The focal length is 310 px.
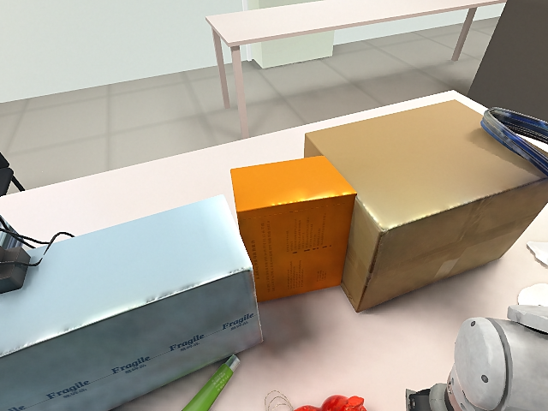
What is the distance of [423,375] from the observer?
570 mm

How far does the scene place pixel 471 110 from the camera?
27.98 inches

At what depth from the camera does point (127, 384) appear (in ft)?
1.652

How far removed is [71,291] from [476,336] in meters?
0.464

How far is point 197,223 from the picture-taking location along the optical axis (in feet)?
1.603

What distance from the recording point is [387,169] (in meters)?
0.566

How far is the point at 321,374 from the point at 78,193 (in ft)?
2.874

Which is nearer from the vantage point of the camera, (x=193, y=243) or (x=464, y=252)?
(x=193, y=243)

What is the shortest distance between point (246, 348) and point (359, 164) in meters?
0.421

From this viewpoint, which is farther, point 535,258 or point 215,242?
point 535,258

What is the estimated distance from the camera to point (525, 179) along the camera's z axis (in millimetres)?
538

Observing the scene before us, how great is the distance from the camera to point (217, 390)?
0.551 m

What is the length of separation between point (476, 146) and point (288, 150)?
60.3 cm

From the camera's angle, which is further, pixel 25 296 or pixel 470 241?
pixel 470 241

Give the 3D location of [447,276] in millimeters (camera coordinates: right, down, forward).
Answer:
(395, 161, 703)

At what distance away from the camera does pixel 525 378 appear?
0.750 ft

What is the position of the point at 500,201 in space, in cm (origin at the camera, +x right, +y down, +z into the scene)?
(39.6, -0.7, 53.9)
